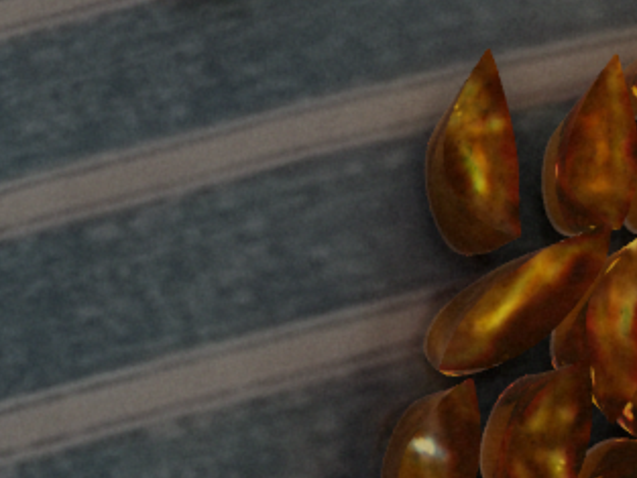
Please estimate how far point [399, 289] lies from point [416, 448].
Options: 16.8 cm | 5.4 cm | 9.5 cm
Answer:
5.4 cm
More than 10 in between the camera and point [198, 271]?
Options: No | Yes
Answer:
No
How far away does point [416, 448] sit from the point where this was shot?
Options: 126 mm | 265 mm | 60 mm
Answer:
126 mm
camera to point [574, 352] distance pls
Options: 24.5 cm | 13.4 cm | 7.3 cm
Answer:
13.4 cm
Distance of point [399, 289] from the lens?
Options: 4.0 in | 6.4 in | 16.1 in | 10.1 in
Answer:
6.4 in
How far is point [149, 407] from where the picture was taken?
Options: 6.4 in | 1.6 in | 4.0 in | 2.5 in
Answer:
6.4 in
